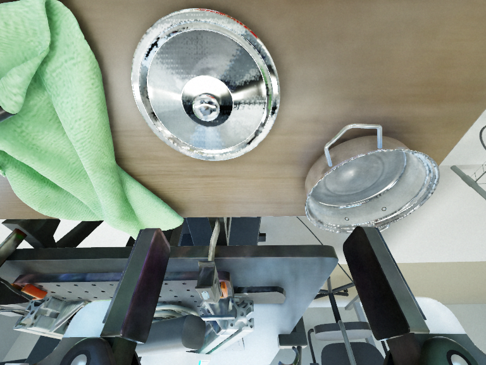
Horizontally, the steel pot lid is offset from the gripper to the left.
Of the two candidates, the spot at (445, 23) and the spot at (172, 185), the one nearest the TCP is the spot at (172, 185).
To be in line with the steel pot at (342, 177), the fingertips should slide nine centimetres to the right.
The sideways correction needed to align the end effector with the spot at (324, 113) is five centimetres to the right.
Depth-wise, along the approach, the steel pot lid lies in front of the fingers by seven centimetres.
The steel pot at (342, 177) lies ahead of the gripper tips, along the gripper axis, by seven centimetres.
